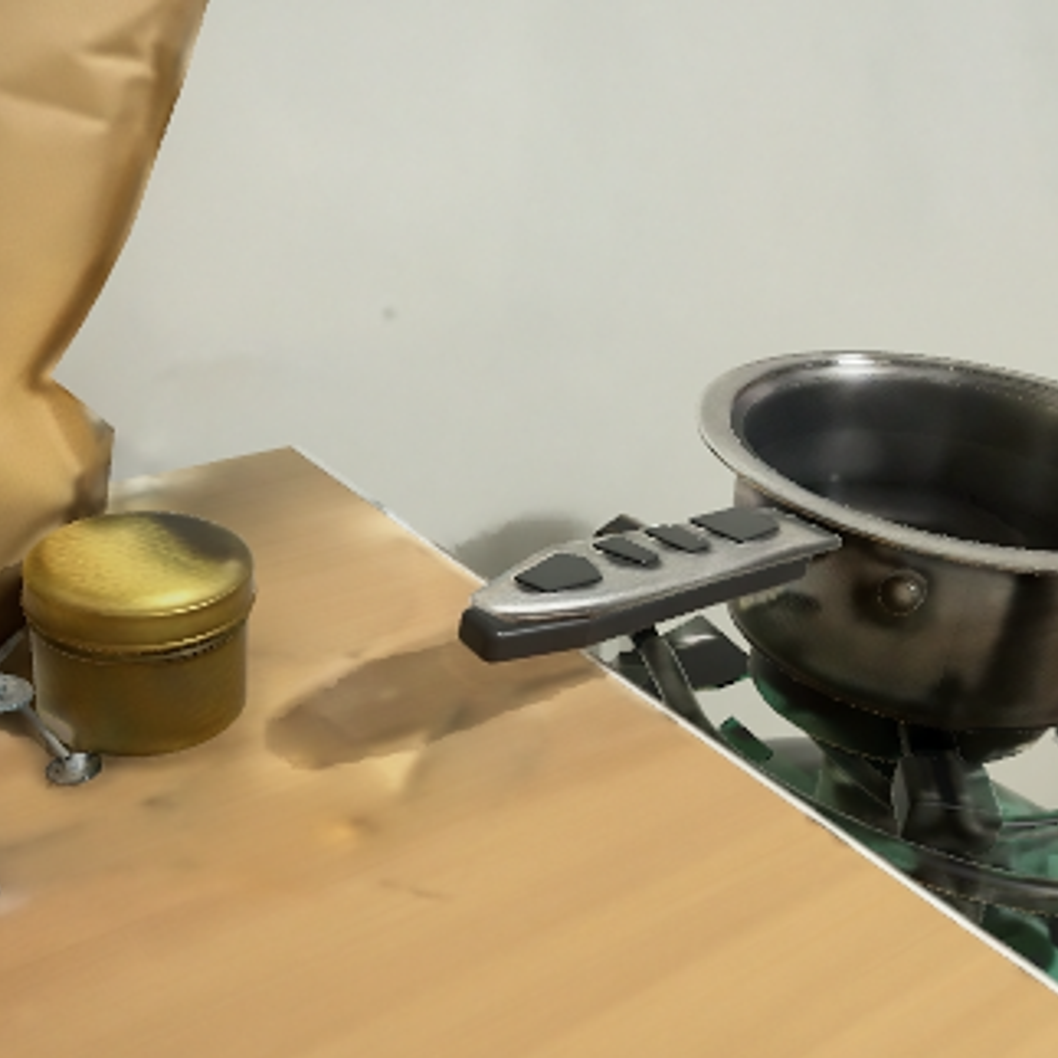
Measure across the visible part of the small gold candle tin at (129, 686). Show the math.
Real span: about 6.3 cm
Endpoints: (36, 688), (248, 685)
Span in pixels = sqrt((248 - 36)^2 + (688 - 685)^2) = 212 px
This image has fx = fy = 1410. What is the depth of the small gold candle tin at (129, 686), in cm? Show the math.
Distance from the camera = focal length * real span / span in pixels = 1410 * 6.3 / 212 = 41.9 cm
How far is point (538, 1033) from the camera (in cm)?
33.7
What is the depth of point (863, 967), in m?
0.365
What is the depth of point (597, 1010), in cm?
34.5
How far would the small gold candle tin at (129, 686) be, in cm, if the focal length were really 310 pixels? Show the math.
Distance from the camera = focal length * real span / span in pixels = 310 * 6.3 / 212 = 9.2 cm
